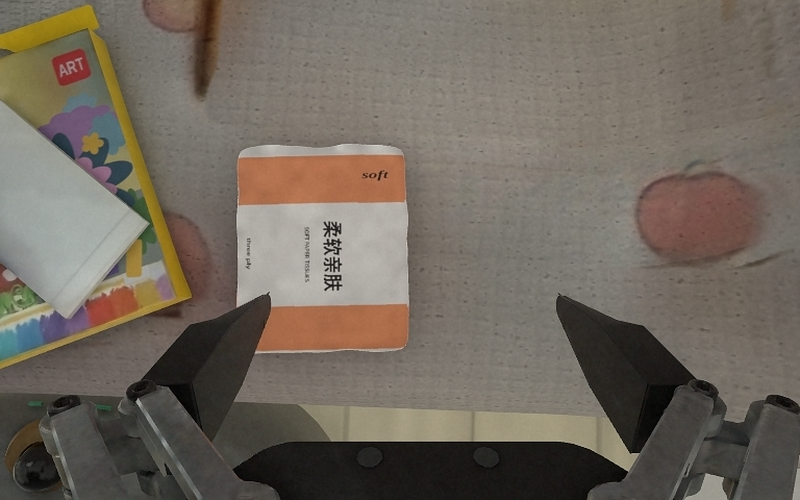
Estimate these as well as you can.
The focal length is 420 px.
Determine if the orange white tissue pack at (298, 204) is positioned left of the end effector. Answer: yes
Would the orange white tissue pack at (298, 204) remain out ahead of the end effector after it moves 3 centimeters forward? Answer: yes
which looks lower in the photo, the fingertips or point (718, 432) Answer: point (718, 432)
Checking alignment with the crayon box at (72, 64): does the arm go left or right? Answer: left
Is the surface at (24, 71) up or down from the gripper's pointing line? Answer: up
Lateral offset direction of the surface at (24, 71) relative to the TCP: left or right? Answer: left
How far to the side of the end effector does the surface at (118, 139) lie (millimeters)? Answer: left: 167 millimeters
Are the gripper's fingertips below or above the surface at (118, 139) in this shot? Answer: below
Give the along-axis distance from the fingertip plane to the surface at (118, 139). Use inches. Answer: 4.0 inches
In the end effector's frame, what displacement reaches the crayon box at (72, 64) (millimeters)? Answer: left: 196 millimeters, then up: 86 millimeters, then forward: 120 millimeters
